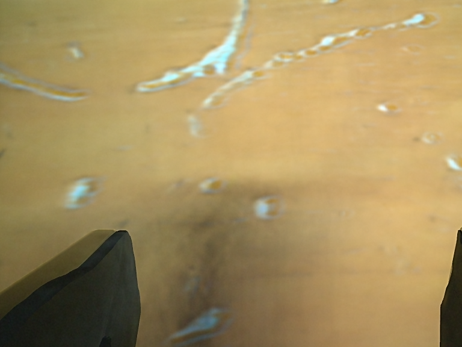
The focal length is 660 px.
Closer to the TCP: the spot at pixel (427, 323) or the spot at pixel (375, 88)?
Answer:
the spot at pixel (427, 323)
Guess how far the spot at pixel (257, 146) is from the lens.
Answer:
around 169mm
Looking at the image, how far left or right of the fingertips is the spot at pixel (257, 146)?
Answer:
10mm left
